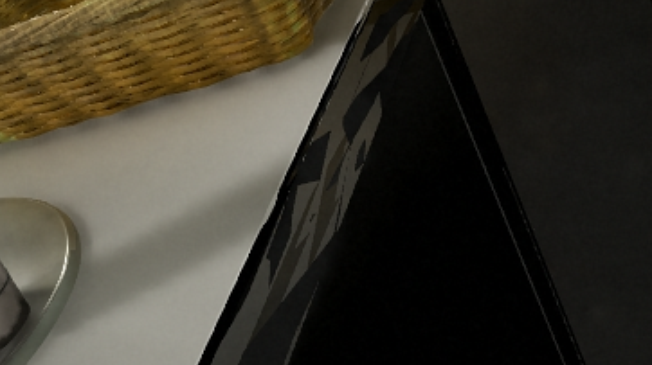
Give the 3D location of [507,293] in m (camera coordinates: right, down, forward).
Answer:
(0.095, 0.059, 0.646)

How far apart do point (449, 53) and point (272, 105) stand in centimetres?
17.4

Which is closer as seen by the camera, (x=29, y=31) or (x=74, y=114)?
(x=29, y=31)

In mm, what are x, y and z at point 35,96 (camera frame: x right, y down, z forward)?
(-136, -41, 561)

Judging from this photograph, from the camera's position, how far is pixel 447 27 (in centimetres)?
65.3

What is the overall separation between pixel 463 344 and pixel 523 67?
0.577 feet

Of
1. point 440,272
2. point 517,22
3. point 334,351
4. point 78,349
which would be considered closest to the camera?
point 78,349

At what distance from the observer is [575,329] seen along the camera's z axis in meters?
0.76

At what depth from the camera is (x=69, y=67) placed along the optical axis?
54.4 centimetres

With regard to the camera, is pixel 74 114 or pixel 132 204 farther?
pixel 74 114

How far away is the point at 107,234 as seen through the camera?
458mm

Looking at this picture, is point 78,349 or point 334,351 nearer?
point 78,349

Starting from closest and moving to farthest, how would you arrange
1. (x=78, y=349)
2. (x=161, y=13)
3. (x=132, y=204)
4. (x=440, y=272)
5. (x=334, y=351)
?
(x=78, y=349) < (x=334, y=351) < (x=132, y=204) < (x=161, y=13) < (x=440, y=272)

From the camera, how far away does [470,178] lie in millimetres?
633

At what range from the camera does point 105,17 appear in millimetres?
511

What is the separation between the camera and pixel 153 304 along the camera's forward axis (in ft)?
1.30

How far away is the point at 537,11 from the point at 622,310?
0.665 ft

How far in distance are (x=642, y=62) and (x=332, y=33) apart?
195 millimetres

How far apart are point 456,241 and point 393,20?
0.11 metres

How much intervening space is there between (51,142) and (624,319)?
0.37 m

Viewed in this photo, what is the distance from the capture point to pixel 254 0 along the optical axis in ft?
1.66

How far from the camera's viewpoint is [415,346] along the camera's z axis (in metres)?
0.51

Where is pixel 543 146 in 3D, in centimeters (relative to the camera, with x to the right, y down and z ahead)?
(12.1, -2.0, 69.0)
